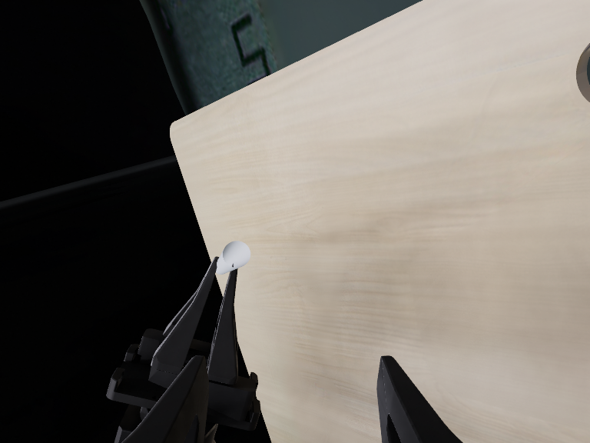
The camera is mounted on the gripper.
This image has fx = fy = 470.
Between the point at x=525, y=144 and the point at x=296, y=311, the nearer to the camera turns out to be the point at x=525, y=144.
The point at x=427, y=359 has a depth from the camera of 460 mm.
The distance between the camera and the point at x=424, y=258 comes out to 422 mm.
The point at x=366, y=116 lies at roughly 417 mm from the camera.
